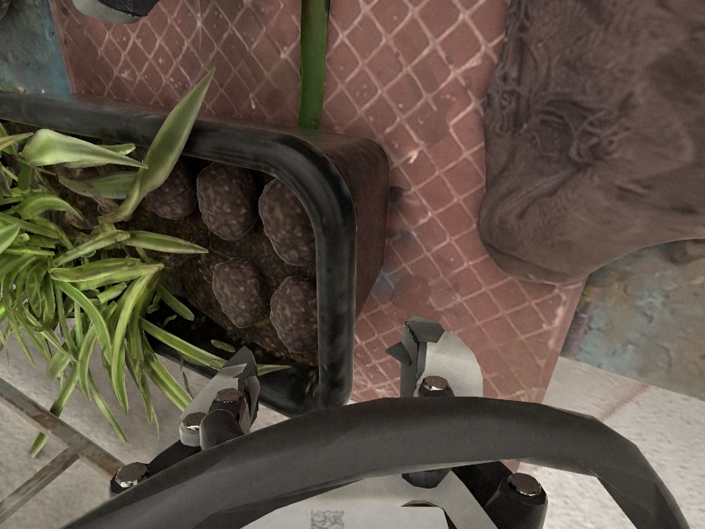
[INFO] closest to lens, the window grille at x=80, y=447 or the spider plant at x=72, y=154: spider plant
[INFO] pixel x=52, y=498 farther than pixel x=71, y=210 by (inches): 3.0
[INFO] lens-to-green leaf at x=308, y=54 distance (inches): 13.2
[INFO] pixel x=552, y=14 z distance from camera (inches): 9.8
